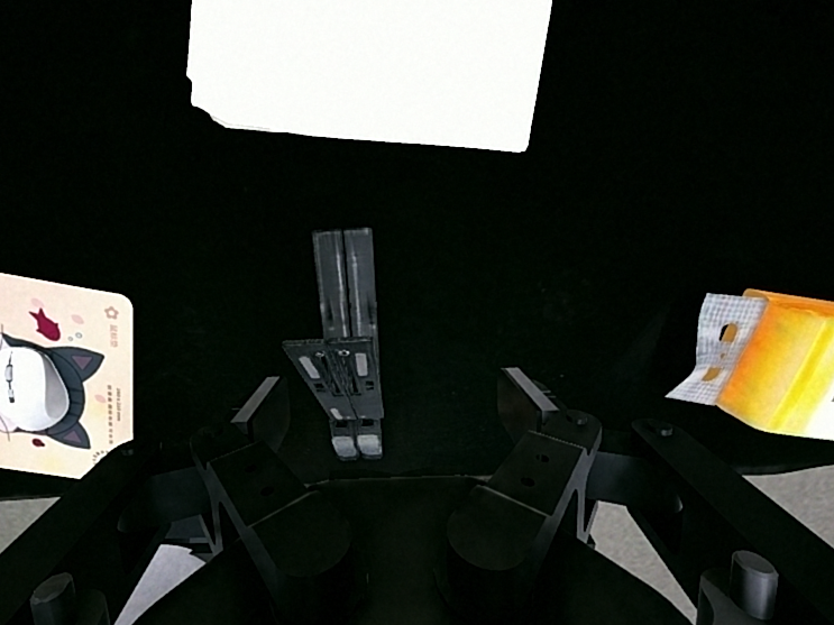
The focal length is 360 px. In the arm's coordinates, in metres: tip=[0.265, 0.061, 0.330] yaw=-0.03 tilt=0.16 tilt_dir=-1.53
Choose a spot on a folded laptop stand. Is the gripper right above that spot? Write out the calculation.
Folded laptop stand: at (359, 354)
Going straight down, the gripper lands at: (385, 259)
Gap right in the image ≈ -0.021 m
Gap up in the image ≈ -0.034 m
Image right, in the arm's axes = (cos(yaw), sin(yaw)) = (cos(-0.03), sin(-0.03)) = (1.000, -0.030)
Image up, in the arm's axes = (-sin(yaw), cos(yaw)) = (0.030, 1.000)
Move = gap right · image right + gap up · image up = -0.021 · (1.000, -0.030) + (-0.034) · (0.030, 1.000) = (-0.022, -0.033) m
Goal = tip + move = (0.265, 0.061) + (-0.022, -0.033) = (0.243, 0.028) m
Length of the move = √((-0.022)² + (-0.033)²) = 0.040 m
Lined up (within 0.02 m)? 0.040 ≥ 0.02, so no
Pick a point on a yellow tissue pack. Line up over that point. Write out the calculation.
Yellow tissue pack: at (798, 392)
Going straight down, the gripper lands at: (385, 259)
Gap right in the image ≈ 0.384 m
Gap up in the image ≈ -0.127 m
Image right, in the arm's axes = (cos(yaw), sin(yaw)) = (cos(-0.03), sin(-0.03)) = (1.000, -0.030)
Image up, in the arm's axes = (-sin(yaw), cos(yaw)) = (0.030, 1.000)
Move = gap right · image right + gap up · image up = 0.384 · (1.000, -0.030) + (-0.127) · (0.030, 1.000) = (0.380, -0.139) m
Goal = tip + move = (0.265, 0.061) + (0.380, -0.139) = (0.645, -0.078) m
Length of the move = √(0.380² + (-0.139)²) = 0.405 m
Lined up before the move (within 0.02 m)? 0.405 ≥ 0.02, so no
